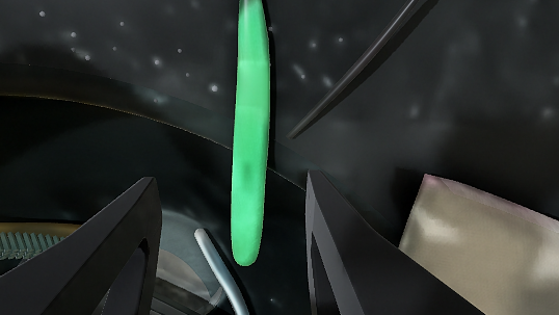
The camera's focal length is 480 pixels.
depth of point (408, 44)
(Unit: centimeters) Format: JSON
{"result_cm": 19.2}
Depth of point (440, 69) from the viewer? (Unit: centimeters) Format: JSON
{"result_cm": 19.6}
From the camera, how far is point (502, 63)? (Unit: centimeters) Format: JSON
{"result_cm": 19.6}
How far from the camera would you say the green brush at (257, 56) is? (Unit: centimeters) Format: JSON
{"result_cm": 18.5}
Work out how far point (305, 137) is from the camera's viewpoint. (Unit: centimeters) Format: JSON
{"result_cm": 20.5}
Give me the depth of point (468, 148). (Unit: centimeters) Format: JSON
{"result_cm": 20.8}
